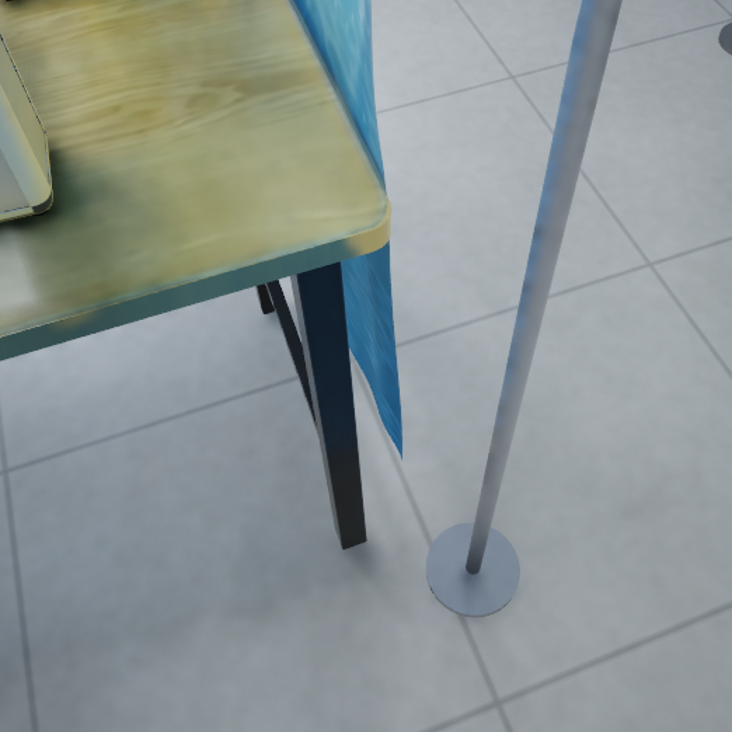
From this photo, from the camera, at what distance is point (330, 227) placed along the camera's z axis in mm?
603

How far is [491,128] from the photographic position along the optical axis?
173.4 cm

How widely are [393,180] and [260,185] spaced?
1.067 meters

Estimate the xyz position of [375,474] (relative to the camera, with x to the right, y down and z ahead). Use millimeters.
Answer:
(15, 175, 1301)

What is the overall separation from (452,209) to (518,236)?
0.145 meters

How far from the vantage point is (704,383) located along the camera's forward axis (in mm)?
1371

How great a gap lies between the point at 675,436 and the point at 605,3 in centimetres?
102.8

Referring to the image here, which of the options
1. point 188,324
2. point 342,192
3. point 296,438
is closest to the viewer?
point 342,192

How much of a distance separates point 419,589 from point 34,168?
2.760ft

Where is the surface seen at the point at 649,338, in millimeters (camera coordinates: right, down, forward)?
(507, -49, 1424)

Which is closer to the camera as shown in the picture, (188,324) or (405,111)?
(188,324)

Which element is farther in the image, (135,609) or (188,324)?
(188,324)

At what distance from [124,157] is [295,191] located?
0.147m

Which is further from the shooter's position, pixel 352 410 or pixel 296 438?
pixel 296 438

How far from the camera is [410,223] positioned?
1591mm

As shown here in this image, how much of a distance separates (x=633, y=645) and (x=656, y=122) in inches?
44.28

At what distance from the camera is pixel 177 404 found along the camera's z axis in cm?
138.5

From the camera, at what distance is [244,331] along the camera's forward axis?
1463 mm

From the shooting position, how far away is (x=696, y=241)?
1541 mm

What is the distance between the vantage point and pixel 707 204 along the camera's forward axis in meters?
1.593

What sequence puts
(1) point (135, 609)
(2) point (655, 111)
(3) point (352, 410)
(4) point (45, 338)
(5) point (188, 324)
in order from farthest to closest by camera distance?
(2) point (655, 111), (5) point (188, 324), (1) point (135, 609), (3) point (352, 410), (4) point (45, 338)

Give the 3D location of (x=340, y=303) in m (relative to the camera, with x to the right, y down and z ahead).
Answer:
(-0.023, -0.057, 0.728)

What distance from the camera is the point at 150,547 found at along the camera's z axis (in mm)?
1250
